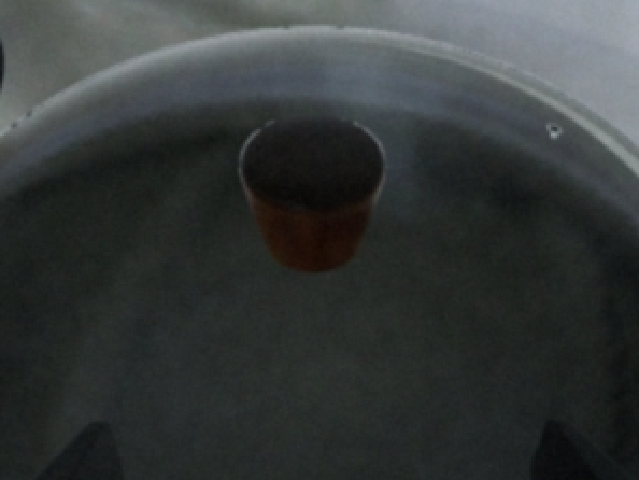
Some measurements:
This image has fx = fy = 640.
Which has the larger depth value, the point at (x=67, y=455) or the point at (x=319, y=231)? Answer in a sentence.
Ranking the point at (x=67, y=455) and the point at (x=319, y=231) by depth, the farther comes out as the point at (x=319, y=231).
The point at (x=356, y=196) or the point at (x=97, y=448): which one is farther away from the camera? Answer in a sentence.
Of the pair the point at (x=356, y=196) and the point at (x=97, y=448), the one farther out is the point at (x=356, y=196).
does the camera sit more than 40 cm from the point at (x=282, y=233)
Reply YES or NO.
NO
